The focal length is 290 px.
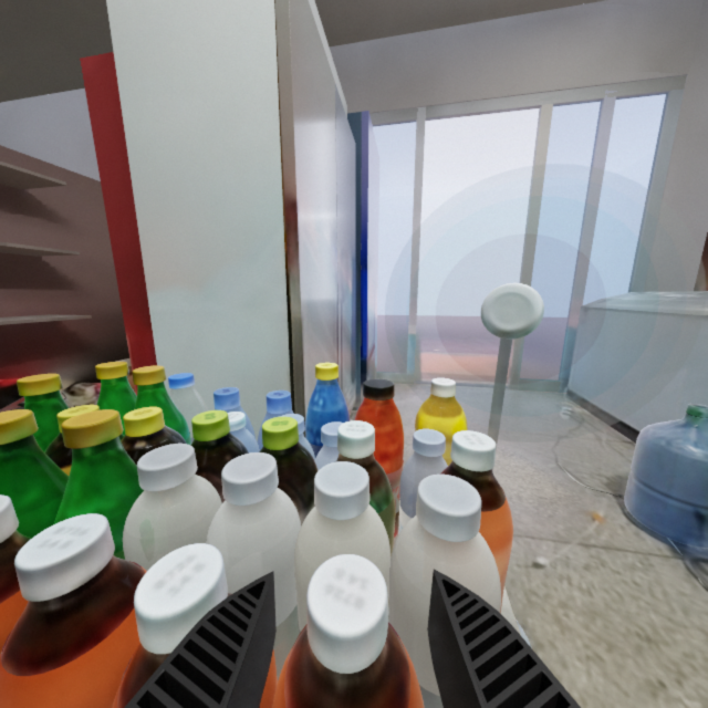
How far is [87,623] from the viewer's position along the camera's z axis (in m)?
0.124

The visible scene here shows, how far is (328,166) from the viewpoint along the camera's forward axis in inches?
44.97

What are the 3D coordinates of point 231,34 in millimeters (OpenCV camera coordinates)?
(-332, -868, 775)

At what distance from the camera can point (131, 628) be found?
0.134m

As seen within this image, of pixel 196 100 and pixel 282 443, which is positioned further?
pixel 196 100

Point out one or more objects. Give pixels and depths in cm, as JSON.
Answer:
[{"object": "tall flat panel", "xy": [308, 122], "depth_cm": 90.4}]

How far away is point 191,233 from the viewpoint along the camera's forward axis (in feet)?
2.971

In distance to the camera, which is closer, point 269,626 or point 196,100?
point 269,626

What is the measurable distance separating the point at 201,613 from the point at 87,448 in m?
0.153

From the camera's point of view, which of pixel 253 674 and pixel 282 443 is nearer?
pixel 253 674

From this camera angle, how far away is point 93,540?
0.419 ft

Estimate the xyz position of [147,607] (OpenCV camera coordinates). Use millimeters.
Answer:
(-72, 89, 100)

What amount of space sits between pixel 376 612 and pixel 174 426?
0.317m

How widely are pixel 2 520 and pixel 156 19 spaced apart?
126.5 centimetres

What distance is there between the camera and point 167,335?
39.12 inches

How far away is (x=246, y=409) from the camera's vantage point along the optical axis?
1005 millimetres

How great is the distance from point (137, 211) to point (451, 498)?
1199mm

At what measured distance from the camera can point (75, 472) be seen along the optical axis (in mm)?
191
